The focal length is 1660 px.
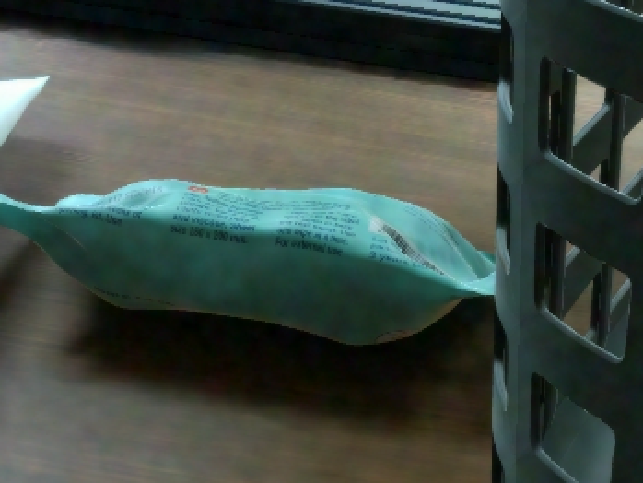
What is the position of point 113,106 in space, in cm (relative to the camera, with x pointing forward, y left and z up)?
(56.0, 7.0, 4.5)

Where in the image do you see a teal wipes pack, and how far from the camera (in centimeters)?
(258,251), 38.6 centimeters

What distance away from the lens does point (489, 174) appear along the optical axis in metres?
0.530

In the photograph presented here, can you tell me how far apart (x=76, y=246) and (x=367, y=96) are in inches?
8.39

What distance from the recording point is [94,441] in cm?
36.0

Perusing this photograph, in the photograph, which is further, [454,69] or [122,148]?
[454,69]

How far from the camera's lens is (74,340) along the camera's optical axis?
0.403 meters

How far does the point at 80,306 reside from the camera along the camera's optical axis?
42.0cm

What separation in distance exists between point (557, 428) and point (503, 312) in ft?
0.238

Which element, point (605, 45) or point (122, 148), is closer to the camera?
point (605, 45)

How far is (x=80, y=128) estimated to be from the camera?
0.538 metres

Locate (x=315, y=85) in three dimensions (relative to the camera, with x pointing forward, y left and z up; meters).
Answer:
(0.598, 0.002, 0.056)

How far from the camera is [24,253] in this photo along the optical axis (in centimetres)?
44.6

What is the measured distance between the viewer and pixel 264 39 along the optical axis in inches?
24.81

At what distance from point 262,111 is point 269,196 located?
16.2cm

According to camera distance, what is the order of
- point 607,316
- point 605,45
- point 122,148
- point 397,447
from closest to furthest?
point 605,45, point 607,316, point 397,447, point 122,148

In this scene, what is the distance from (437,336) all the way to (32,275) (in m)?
0.107

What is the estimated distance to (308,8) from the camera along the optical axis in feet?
2.039
